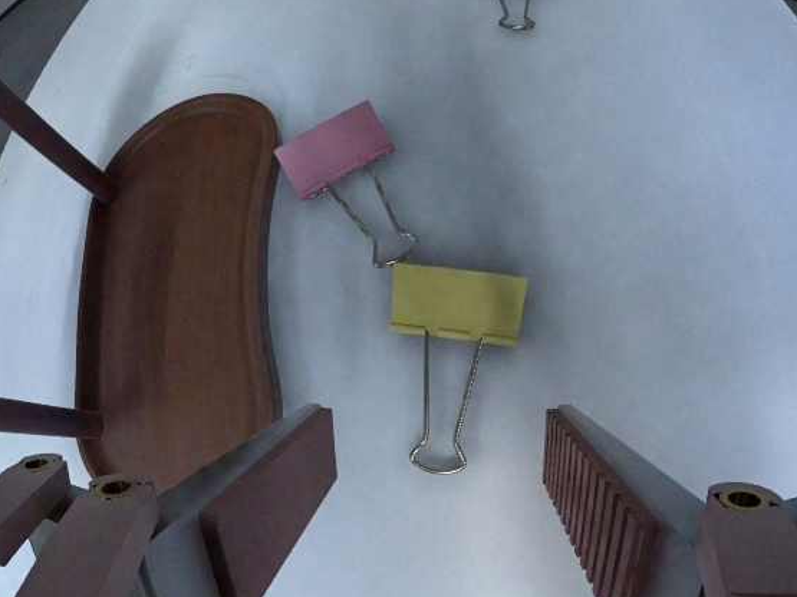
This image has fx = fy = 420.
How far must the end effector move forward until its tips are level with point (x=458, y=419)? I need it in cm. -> Around 5.4 centimeters to go.
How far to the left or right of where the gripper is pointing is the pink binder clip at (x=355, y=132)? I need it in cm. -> 4.2 centimeters left, approximately.
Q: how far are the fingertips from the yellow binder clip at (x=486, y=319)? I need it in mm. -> 69 millimeters.
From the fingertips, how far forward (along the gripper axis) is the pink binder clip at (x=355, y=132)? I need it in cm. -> Still 8.4 centimeters.
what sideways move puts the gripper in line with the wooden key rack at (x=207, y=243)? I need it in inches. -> That's 4.6 inches left.
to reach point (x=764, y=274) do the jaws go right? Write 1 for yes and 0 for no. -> 1
